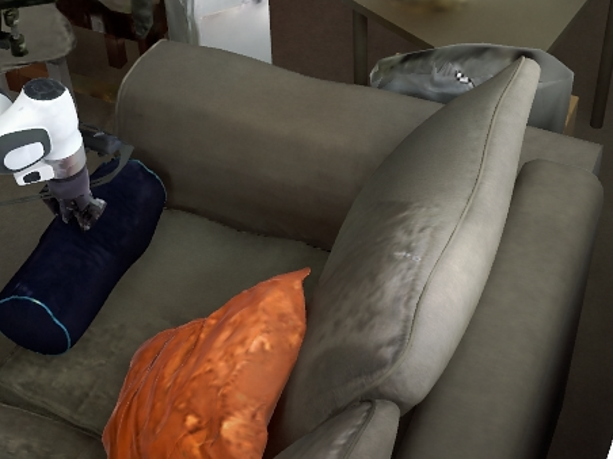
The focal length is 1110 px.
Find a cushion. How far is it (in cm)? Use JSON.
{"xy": [434, 272], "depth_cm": 157.2}
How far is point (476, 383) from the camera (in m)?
1.62
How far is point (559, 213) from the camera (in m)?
1.85
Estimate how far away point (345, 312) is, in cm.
163.0
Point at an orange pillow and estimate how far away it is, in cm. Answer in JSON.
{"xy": [194, 368], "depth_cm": 172.8}
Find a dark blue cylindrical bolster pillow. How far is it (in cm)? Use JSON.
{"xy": [46, 320], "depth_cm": 197.3}
